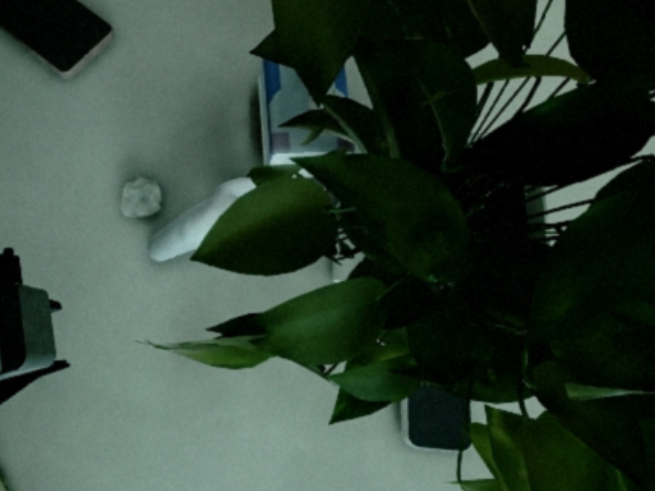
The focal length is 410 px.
### Which one is deeper in the image, the black phone seen at (x=20, y=11) or the green potted plant seen at (x=433, y=289)? Answer in a sentence.
Of the green potted plant seen at (x=433, y=289) and the black phone seen at (x=20, y=11), the camera is farther from the black phone.

### Which one is deeper in the image, the point at (x=395, y=133) or the point at (x=114, y=370)? Answer in a sentence.
Of the point at (x=114, y=370) and the point at (x=395, y=133), the camera is farther from the point at (x=114, y=370).

### Which one is deeper in the image, the point at (x=53, y=193) or the point at (x=482, y=359)? Answer in a sentence.
Of the point at (x=482, y=359) and the point at (x=53, y=193), the camera is farther from the point at (x=53, y=193).

### Which one is deeper in the image, the point at (x=397, y=215) or the point at (x=449, y=412)? Answer in a sentence.
Of the point at (x=449, y=412) and the point at (x=397, y=215), the camera is farther from the point at (x=449, y=412).

### Estimate the true distance between the point at (x=114, y=370) and the black phone seen at (x=20, y=11). I need it in millimetres. Answer in a sentence.
The 3D distance between the point at (x=114, y=370) and the black phone seen at (x=20, y=11) comes to 425 millimetres.

### Distance from the green potted plant seen at (x=433, y=289) to the point at (x=482, y=359), in millimetres? Answer in a sentence.
Taking depth into account, the point at (x=482, y=359) and the green potted plant seen at (x=433, y=289) are 64 millimetres apart.

### Distance of the point at (x=28, y=143) from camera < 600 millimetres?
yep

